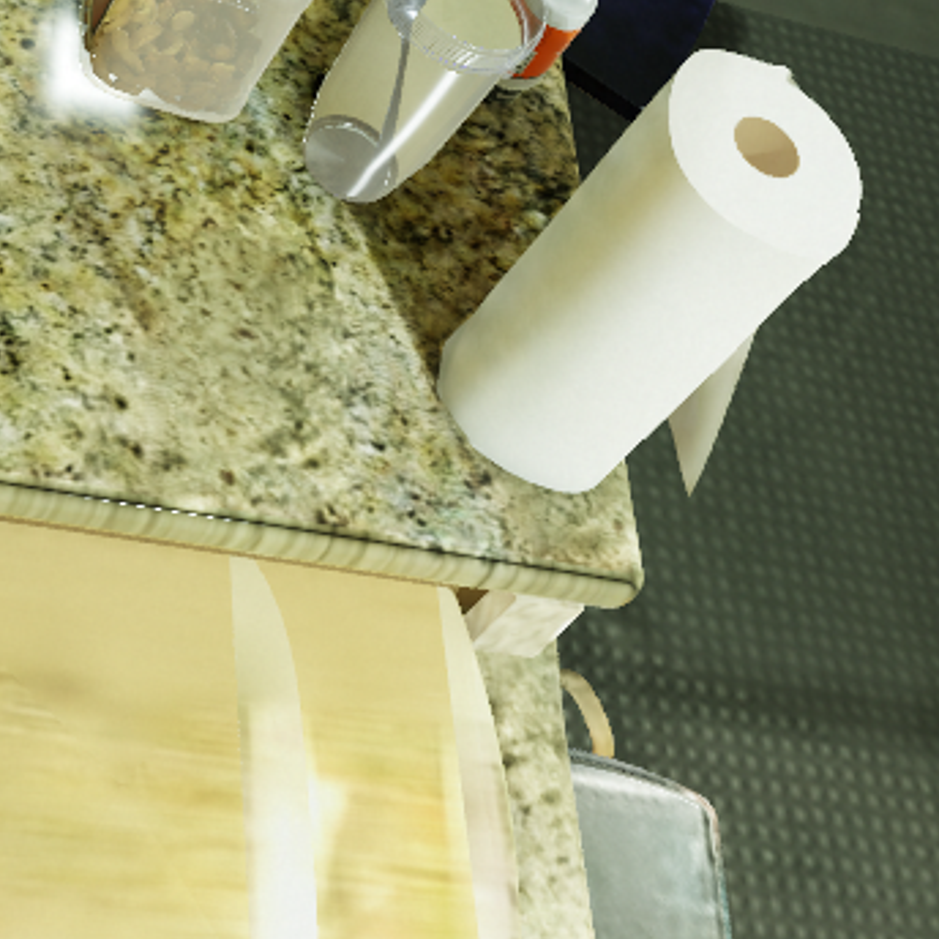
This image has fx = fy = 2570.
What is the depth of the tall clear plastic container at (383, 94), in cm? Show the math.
Physical size ≈ 9.1 cm
Edge pixels: (352, 32), (479, 100)
Apparent size = √((479 - 352)² + (100 - 32)²) = 144 px
Depth = focal length × physical size / apparent size = 2570 × 9.1 / 144 = 162.4 cm
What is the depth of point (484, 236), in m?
1.719
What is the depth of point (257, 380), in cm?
157.0
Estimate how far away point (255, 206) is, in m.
1.649
